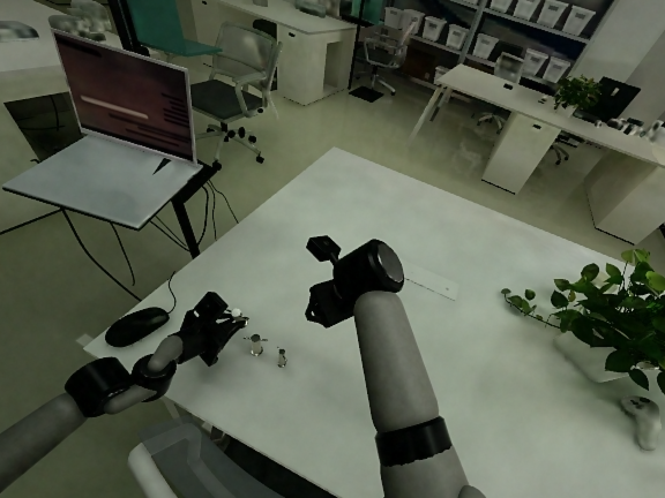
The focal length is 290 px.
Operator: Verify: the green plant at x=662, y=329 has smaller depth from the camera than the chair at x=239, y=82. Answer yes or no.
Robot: Yes.
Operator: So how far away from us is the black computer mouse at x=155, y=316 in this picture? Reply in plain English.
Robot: The z-distance from the camera to the black computer mouse at x=155, y=316 is 716 mm.
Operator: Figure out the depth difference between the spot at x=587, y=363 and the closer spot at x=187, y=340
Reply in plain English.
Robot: The spot at x=587, y=363 sits deeper in the scene than the spot at x=187, y=340, by 169 mm.
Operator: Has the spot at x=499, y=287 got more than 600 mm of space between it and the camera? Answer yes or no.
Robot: Yes.
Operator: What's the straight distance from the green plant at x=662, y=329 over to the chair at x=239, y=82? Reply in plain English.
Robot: The actual distance between the green plant at x=662, y=329 and the chair at x=239, y=82 is close to 2349 mm.
